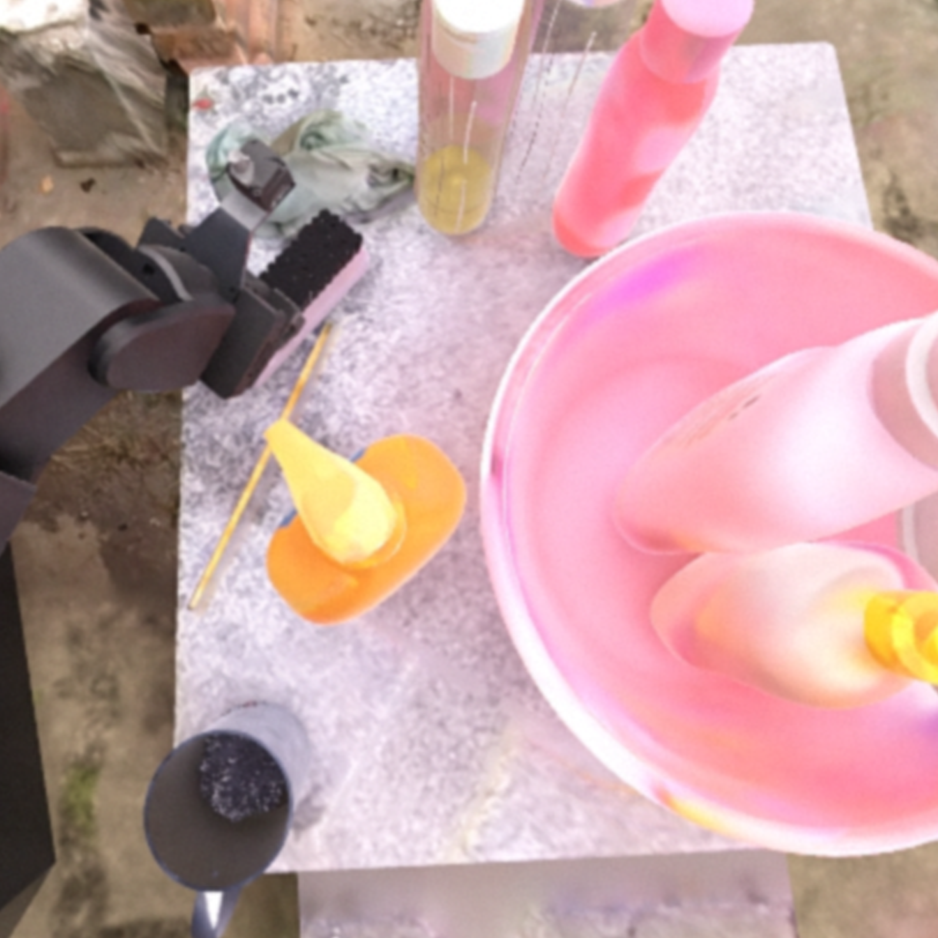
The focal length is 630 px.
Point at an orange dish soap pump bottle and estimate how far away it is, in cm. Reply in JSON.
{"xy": [366, 539], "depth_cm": 20.4}
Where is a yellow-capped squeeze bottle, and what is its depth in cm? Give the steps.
Location: (881, 615)
Endpoints: (860, 706), (888, 547)
Apparent size = sqrt((888 - 860)**2 + (706 - 547)**2) = 161 px
True size ~ 7.3 cm
Distance from the camera = focal length * true size / apparent size = 630 * 7.3 / 161 = 28.6 cm
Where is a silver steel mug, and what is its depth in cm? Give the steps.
Location: (225, 851)
Endpoints: (159, 767), (279, 851)
Apparent size = sqrt((279 - 159)**2 + (851 - 767)**2) = 146 px
True size ~ 8.1 cm
Distance from the camera = focal length * true size / apparent size = 630 * 8.1 / 146 = 35.0 cm
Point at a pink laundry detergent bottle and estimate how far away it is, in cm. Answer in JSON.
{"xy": [765, 472], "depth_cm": 28.0}
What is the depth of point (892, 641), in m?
0.25
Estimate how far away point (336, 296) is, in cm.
48.5
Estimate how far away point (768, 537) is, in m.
0.30
